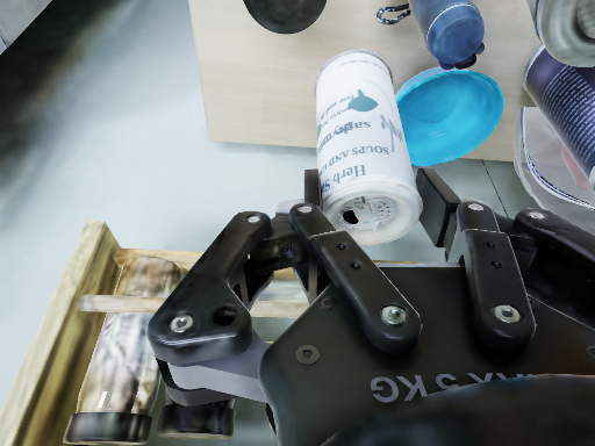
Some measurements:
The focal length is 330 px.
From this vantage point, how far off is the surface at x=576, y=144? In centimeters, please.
It's about 27.5 cm away.
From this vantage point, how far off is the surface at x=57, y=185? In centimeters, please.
It's about 37.9 cm away.
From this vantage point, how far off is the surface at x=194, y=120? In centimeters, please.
It's about 46.3 cm away.
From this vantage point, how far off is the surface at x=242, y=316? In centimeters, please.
It's about 8.0 cm away.
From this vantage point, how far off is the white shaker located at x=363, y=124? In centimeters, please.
It's about 16.2 cm away.
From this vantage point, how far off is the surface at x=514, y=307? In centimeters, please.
It's about 7.7 cm away.
